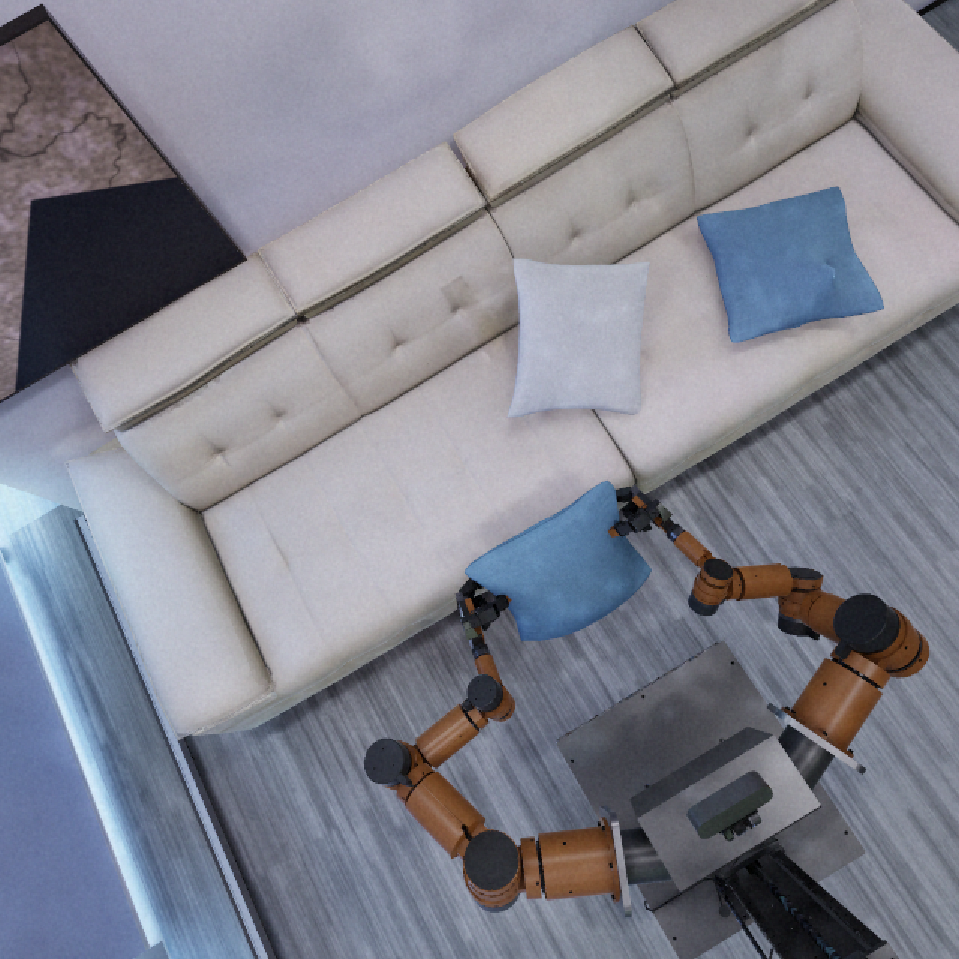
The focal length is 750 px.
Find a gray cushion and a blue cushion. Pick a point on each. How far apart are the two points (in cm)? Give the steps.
Gray cushion: at (579, 343), depth ≈ 205.5 cm
Blue cushion: at (541, 577), depth ≈ 193.3 cm
Difference across the image ≈ 63.5 cm
Depth difference = 205.5 − 193.3 = 12.2 cm
Distance = √(difference across the image² + depth difference²) = √(63.5² + 12.2²) = 64.7 cm
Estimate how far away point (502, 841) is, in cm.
159.9
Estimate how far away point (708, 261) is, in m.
2.299
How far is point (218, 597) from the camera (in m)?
2.195
